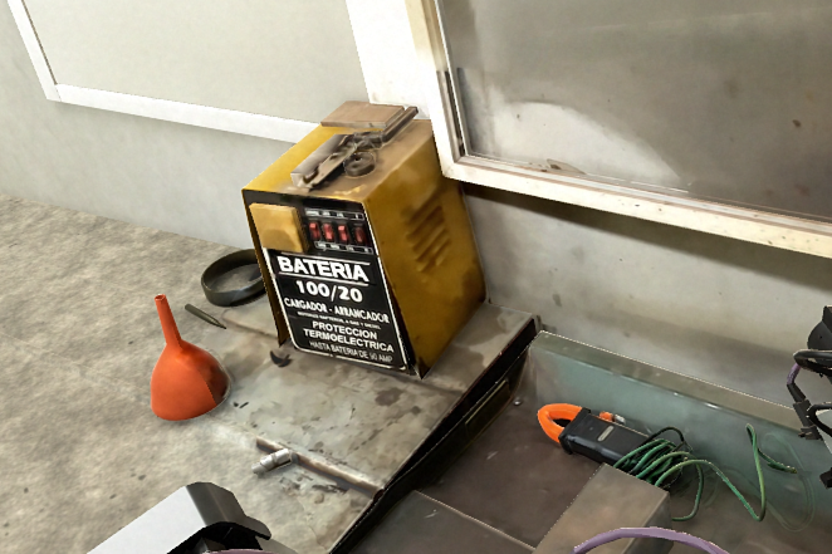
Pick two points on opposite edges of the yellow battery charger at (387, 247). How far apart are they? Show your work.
Real size ≈ 29.9 cm
Edge pixels: (262, 278), (472, 227)
Size in the image = sqrt((472 - 262)^2 + (278 - 227)^2) = 216 px
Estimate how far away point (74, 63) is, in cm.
190.0
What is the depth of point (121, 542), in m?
0.402
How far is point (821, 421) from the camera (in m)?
0.809
